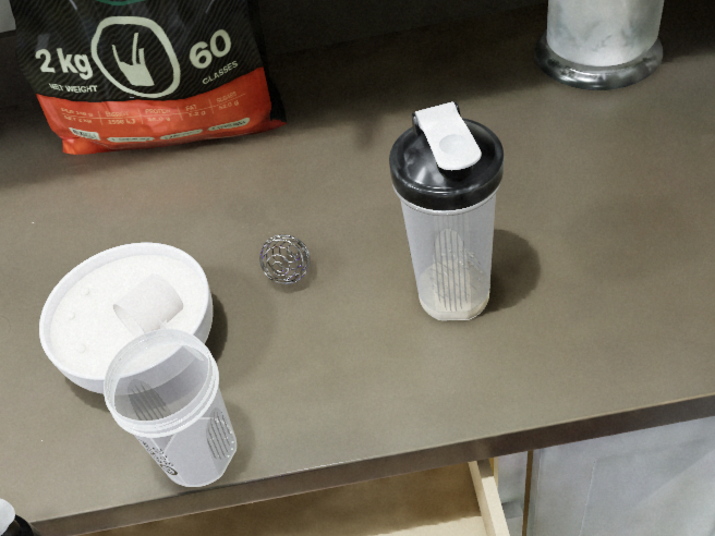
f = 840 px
Distance from the surface at (100, 297) to the clear open shaker cup at (180, 414)?
=> 234 millimeters
Distance from the closed shaker bottle at (448, 255) to the surface at (252, 230)?
=> 283 millimeters
Distance from the surface at (291, 17) to the surface at (646, 5)?
=> 446 millimeters
Distance from the surface at (410, 109) to the surface at (183, 148)?
=> 288 millimeters
Find the depth of the closed shaker bottle at (448, 255).
=> 748 millimeters
